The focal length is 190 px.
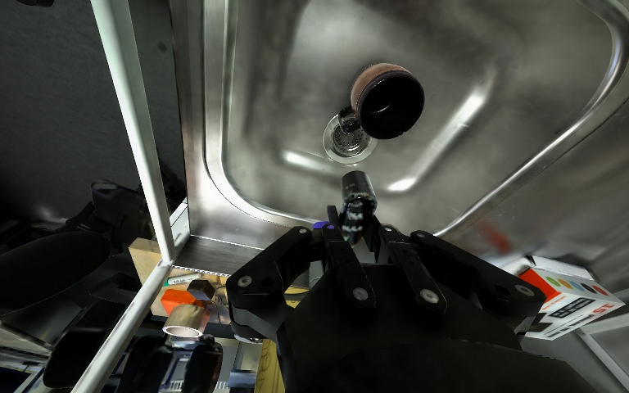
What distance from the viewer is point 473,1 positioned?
23.5cm

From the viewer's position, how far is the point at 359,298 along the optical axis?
0.223 ft

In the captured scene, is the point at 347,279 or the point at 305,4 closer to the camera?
the point at 347,279

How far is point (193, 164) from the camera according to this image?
0.884ft

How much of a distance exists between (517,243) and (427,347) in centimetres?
52.7

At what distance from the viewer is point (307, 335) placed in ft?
0.203

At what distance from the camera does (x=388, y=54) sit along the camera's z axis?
30.5 centimetres

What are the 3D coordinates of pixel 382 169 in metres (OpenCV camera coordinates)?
(0.160, -0.064, 0.443)

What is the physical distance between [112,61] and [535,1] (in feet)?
1.268

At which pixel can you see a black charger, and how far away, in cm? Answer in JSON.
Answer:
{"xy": [196, 288], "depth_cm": 45.1}

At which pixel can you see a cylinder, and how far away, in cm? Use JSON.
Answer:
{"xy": [363, 204], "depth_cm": 12.5}

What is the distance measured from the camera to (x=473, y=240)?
0.378 metres

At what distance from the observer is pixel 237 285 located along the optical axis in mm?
77

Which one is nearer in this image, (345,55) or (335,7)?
(335,7)

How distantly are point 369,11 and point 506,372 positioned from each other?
1.261 ft

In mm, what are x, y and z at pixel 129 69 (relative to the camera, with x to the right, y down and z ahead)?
(-145, -100, 149)

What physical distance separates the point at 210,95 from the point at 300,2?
19.4 centimetres

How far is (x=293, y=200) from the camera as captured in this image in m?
0.361

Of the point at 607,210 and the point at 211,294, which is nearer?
the point at 607,210
